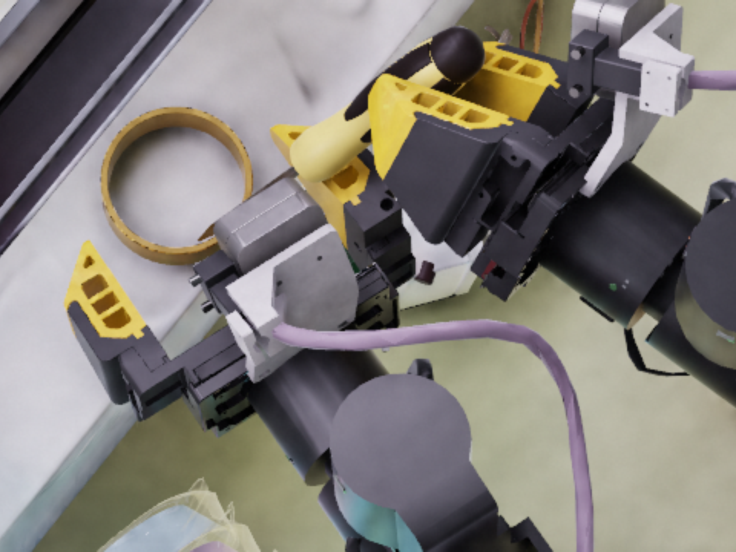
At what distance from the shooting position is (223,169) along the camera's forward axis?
4.917 feet

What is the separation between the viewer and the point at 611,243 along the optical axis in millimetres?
1332

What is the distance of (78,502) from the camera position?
159.7 centimetres

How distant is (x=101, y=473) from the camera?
1601 millimetres

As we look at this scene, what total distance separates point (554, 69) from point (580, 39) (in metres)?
0.08

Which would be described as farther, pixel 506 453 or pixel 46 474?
pixel 506 453

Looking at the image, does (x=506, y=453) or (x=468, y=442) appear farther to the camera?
(x=506, y=453)

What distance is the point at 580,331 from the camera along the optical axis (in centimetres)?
163.2

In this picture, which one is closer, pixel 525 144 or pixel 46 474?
pixel 525 144

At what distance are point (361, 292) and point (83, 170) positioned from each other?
166mm

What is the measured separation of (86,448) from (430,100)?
26.3 centimetres

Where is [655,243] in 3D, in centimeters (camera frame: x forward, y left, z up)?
(133.0, -11.6, 1.3)

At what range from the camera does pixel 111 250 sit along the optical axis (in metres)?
1.49

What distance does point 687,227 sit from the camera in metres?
1.33

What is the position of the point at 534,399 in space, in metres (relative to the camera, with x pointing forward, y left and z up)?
(1.623, -0.082, -0.061)

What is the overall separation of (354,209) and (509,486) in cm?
25.1

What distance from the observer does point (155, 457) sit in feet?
5.26
